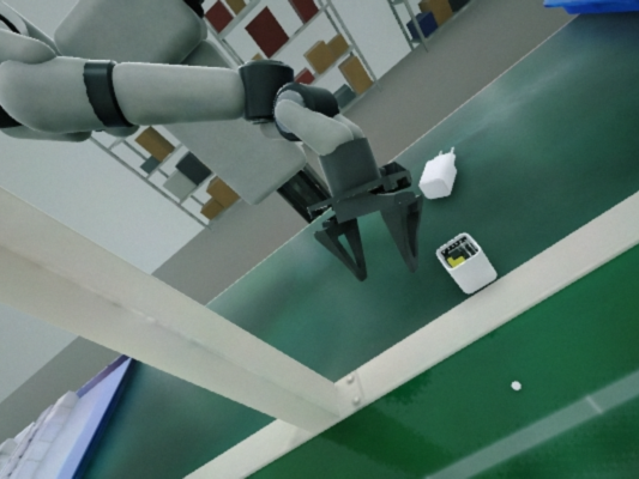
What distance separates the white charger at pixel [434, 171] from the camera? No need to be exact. It's roughly 0.42 metres from the lens.
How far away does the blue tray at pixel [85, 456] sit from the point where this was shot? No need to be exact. About 0.60 metres.
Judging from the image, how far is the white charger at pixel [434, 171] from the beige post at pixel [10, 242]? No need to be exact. About 0.42 metres.
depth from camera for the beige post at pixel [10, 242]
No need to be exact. Close to 0.17 metres.
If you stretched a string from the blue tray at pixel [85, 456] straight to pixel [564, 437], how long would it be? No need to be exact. I get 0.77 metres.
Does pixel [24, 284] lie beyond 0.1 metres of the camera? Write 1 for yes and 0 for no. 1
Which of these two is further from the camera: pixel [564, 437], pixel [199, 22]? Pixel [199, 22] sits farther back.
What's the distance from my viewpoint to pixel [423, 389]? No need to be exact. Approximately 0.29 metres.
